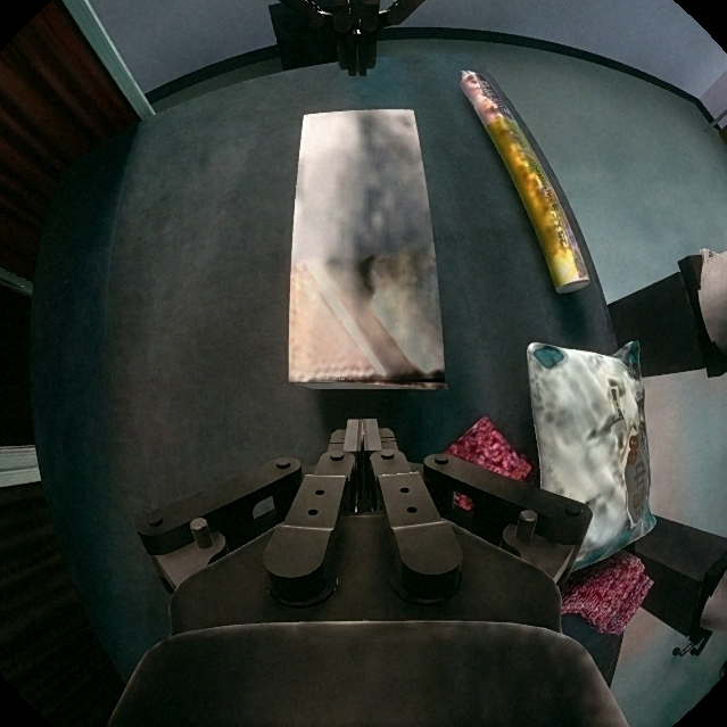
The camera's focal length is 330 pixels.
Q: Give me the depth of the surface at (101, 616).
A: Roughly 9.5 in.
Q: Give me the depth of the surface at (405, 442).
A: Roughly 10.8 in.
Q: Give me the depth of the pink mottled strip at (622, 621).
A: Roughly 9.3 in.
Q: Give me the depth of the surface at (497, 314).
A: Roughly 11.3 in.
